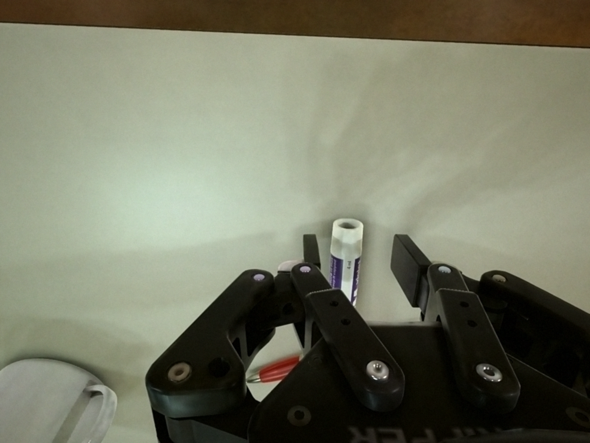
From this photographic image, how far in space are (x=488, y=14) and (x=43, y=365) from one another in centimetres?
106.9

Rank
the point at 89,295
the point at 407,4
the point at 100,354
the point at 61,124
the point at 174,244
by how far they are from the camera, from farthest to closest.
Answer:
1. the point at 407,4
2. the point at 100,354
3. the point at 89,295
4. the point at 174,244
5. the point at 61,124

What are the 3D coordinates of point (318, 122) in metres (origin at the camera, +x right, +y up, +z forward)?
(0.012, 0.048, 0.148)

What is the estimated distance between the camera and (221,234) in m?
0.182

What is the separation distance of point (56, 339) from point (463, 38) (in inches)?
39.67

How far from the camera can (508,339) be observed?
0.384 ft

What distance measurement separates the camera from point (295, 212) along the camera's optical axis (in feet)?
0.573

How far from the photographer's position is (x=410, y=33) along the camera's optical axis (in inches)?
30.82

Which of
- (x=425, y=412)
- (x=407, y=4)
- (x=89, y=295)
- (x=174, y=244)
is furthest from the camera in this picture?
(x=407, y=4)

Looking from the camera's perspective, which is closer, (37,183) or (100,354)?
(37,183)

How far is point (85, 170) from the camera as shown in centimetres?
16.1

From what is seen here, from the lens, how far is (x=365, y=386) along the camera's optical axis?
0.067m

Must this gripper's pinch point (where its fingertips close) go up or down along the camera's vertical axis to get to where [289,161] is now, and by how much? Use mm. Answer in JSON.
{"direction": "up", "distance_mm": 47}

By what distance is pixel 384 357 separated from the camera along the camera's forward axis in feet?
0.242

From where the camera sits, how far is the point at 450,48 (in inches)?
5.20

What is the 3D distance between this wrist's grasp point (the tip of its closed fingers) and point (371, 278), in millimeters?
41

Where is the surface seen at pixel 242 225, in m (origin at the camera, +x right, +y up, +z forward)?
(-0.031, -0.002, 0.179)

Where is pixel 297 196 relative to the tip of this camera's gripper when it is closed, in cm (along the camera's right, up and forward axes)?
(-3.1, 3.0, -0.2)

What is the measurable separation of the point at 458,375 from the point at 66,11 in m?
1.066

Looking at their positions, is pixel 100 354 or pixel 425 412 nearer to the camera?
pixel 425 412

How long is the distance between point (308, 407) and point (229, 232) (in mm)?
125

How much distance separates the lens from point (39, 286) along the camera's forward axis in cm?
20.3

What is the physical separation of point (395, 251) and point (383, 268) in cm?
3.6

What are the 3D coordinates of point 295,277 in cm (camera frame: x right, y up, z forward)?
(0.0, -2.2, 11.7)

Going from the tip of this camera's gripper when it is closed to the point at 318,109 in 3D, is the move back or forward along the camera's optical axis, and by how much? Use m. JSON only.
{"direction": "back", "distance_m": 0.026}

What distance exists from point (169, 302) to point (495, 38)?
3.268ft

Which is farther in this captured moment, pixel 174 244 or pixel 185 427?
pixel 174 244
